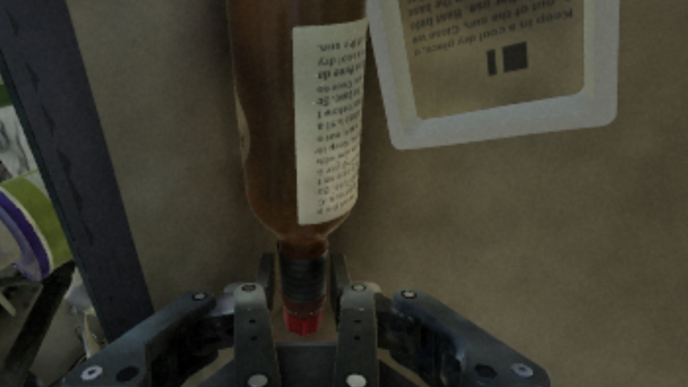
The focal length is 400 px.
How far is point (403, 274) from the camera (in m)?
0.210
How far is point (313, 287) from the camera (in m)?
0.204
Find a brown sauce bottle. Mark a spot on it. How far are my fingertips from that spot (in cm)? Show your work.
Where the fingertips would meet: at (302, 274), depth ≈ 20.5 cm
Brown sauce bottle: at (311, 134), depth ≈ 14.6 cm
Forward = object depth − fingertip depth = 14.6 − 20.5 = -5.9 cm
Right of the fingertips ≈ 0.3 cm
Down from the fingertips ≈ -6.2 cm
Distance = √(forward² + right² + down²) = √((-5.9)² + 0.3² + (-6.2)²) = 8.6 cm
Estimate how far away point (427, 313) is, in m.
0.140
